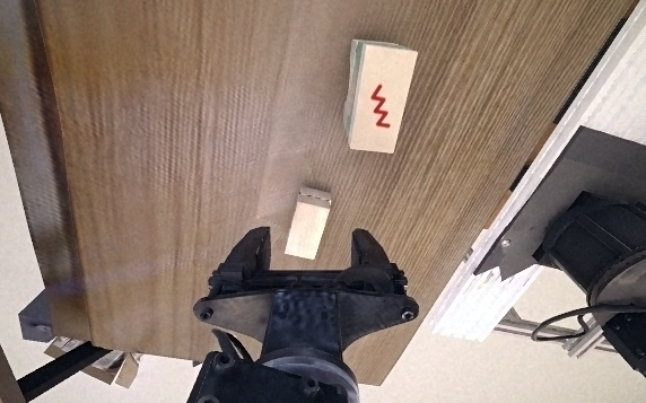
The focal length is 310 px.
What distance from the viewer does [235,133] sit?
27.0cm

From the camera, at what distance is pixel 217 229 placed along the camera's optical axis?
31.8 cm

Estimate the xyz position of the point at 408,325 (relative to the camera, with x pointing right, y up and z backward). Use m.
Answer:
(0.111, -0.163, -0.397)

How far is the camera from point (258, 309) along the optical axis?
139mm

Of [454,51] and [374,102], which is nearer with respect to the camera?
[374,102]

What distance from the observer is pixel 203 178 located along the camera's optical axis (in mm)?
290

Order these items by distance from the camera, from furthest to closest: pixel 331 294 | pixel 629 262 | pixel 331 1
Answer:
pixel 629 262, pixel 331 1, pixel 331 294

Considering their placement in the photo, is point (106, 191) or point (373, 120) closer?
point (373, 120)

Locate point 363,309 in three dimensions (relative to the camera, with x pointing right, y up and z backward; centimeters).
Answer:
(1.8, -5.0, -13.9)

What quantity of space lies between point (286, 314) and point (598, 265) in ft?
0.970

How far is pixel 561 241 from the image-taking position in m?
0.309

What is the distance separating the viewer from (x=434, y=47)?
24.0 cm

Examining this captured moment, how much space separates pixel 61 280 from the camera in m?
0.353

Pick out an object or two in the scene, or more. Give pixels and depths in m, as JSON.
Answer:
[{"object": "rectangular block", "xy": [310, 217], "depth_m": 0.277}, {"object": "wooden rectangle", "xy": [376, 73], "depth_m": 0.178}]

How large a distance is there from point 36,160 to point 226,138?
0.590ft

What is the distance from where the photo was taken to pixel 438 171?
290mm

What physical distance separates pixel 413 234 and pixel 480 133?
116mm

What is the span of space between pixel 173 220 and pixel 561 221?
395 millimetres
